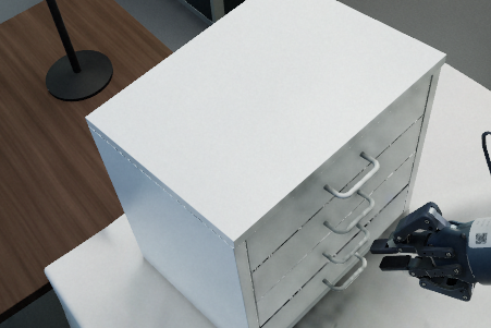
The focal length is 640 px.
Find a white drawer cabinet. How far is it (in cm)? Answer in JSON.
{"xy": [287, 181], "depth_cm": 67.8}
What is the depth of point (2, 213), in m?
1.197
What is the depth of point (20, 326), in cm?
185.1
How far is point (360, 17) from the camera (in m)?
0.813
